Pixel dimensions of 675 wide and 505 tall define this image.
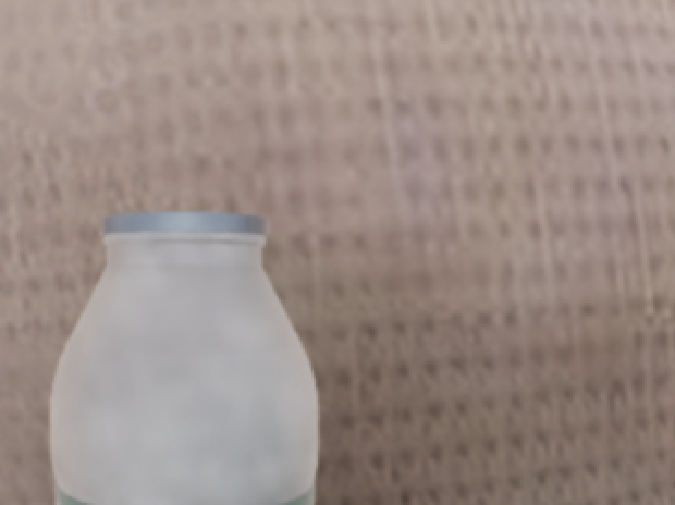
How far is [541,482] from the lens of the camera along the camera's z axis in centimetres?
19.2

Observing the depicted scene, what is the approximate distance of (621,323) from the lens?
19.7cm

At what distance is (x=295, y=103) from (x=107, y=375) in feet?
0.400

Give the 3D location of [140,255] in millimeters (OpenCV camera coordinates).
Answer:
(-24, 0, 85)

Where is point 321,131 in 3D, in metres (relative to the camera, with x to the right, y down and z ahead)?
(-0.004, -0.032, 0.188)

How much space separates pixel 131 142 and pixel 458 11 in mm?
98

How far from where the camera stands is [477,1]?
195 mm

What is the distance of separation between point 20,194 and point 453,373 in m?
0.125

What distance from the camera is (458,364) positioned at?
19.0cm

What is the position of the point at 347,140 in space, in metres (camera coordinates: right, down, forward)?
(0.003, -0.029, 0.188)

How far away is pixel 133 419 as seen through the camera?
76 mm

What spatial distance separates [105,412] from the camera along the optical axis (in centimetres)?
7.7

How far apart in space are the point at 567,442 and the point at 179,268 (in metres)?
0.148

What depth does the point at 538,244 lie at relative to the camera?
0.195 m

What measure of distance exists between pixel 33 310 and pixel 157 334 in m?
0.112

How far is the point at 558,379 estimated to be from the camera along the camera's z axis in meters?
0.194

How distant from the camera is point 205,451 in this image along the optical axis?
0.077m
